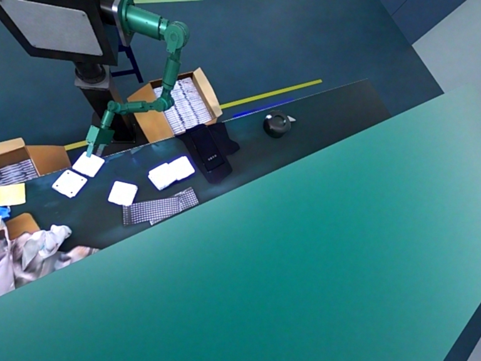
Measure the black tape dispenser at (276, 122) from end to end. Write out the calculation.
Physical size ≈ 21.5 cm
Endpoints: (266, 133), (285, 114)
Size in pixels = sqrt((285 - 266)^2 + (133 - 114)^2) = 27 px
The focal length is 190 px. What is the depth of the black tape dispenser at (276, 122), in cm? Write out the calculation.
Distance from the camera = focal length * physical size / size in pixels = 190 * 21.5 / 27 = 151.3 cm
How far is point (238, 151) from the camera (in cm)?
143.5
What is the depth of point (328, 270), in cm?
74.6
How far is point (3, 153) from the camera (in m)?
1.244
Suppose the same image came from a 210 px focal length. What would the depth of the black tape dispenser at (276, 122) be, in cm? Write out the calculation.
Distance from the camera = focal length * physical size / size in pixels = 210 * 21.5 / 27 = 167.2 cm
